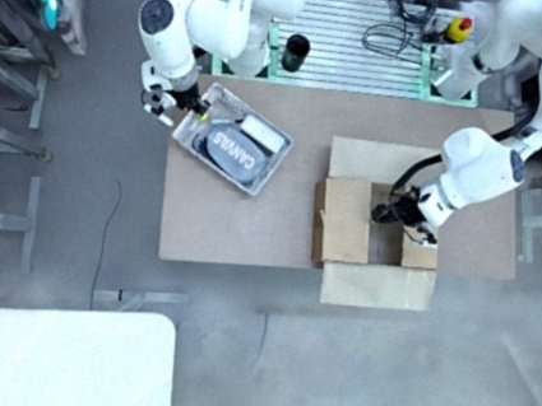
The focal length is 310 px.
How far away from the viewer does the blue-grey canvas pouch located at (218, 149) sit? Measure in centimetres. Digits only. 91.0
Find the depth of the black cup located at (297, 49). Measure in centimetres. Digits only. 119.0
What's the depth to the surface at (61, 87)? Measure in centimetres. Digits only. 174.4
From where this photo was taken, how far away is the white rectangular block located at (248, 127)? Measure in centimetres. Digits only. 92.1
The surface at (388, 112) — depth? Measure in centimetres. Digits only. 109.5
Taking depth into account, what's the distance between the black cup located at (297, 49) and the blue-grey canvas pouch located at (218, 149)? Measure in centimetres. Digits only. 55.6
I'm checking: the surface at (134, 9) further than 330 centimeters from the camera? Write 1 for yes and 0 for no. 0
